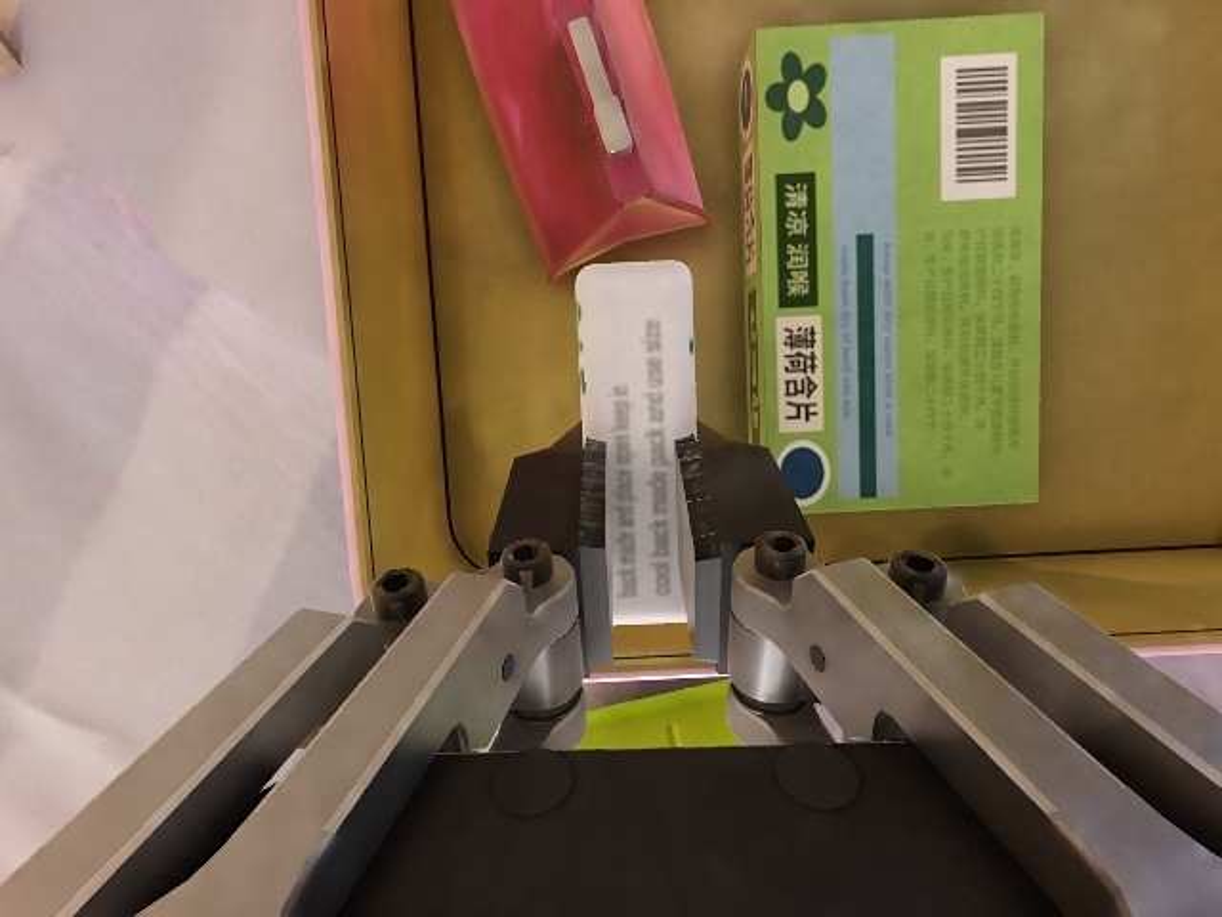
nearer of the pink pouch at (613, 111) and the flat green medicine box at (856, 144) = The pink pouch
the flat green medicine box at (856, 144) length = 4.7 in
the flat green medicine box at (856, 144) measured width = 2.8 in
